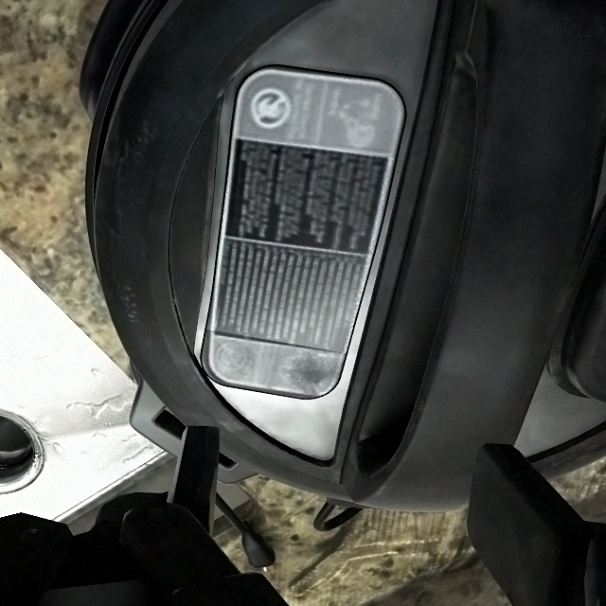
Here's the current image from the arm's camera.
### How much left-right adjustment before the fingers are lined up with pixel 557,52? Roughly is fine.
Right: 2 in.

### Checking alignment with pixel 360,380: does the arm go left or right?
Right.

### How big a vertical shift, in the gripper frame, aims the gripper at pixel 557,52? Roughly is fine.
Up: 3 in.

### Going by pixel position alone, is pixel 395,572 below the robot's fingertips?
Yes.

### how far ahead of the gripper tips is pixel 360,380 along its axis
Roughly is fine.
3 in.

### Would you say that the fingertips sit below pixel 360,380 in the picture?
Yes.

